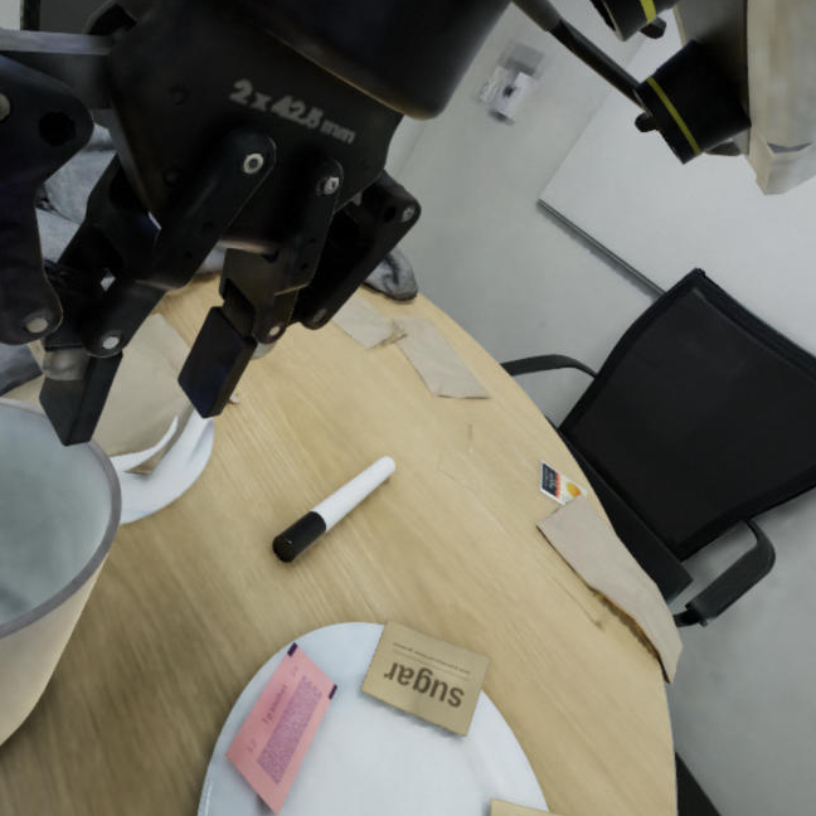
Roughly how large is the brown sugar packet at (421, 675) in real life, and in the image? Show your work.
True size ≈ 7.0 cm
Edge pixels: (372, 657), (478, 697)
Size in pixels = sqrt((478 - 372)^2 + (697 - 657)^2) = 113 px
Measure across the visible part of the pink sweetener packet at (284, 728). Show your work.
True size ≈ 3.5 cm
Edge pixels: (251, 709), (310, 743)
Size in pixels = sqrt((310 - 251)^2 + (743 - 709)^2) = 68 px
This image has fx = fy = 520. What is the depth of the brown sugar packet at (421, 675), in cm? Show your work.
Depth = focal length * true size / size in pixels = 520 * 7.0 / 113 = 32.2 cm
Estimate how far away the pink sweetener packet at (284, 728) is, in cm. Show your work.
Depth = focal length * true size / size in pixels = 520 * 3.5 / 68 = 26.8 cm
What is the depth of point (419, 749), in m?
0.282
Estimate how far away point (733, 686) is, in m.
1.095
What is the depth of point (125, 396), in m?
0.358
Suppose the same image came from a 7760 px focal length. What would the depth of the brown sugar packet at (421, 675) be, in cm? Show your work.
Depth = focal length * true size / size in pixels = 7760 * 7.0 / 113 = 480.7 cm
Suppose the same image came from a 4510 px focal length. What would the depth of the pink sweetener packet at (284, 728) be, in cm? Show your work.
Depth = focal length * true size / size in pixels = 4510 * 3.5 / 68 = 232.1 cm
